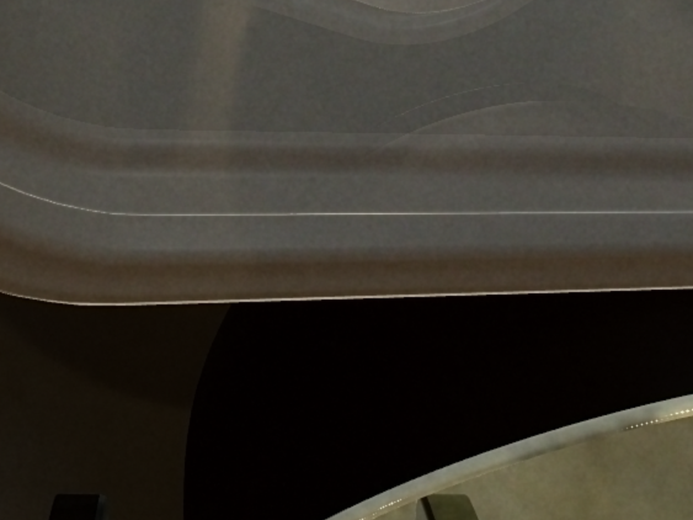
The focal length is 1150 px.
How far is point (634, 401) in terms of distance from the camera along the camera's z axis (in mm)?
114

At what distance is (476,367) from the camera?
12.0 cm

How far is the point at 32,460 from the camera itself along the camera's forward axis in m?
0.21

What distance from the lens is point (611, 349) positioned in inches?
4.64

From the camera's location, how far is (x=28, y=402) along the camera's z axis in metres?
0.20

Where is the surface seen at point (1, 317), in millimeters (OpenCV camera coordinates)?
(-58, 10, 188)

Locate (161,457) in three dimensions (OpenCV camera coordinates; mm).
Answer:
(-36, 38, 221)

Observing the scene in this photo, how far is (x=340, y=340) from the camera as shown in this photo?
0.13 meters

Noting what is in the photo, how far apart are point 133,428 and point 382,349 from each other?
0.10m

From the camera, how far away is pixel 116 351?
7.92 inches

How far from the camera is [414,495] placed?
4.63 inches

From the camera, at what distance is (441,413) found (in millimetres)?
119

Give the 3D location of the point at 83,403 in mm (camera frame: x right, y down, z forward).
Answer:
(-48, 26, 206)

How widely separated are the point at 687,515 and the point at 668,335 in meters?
0.10
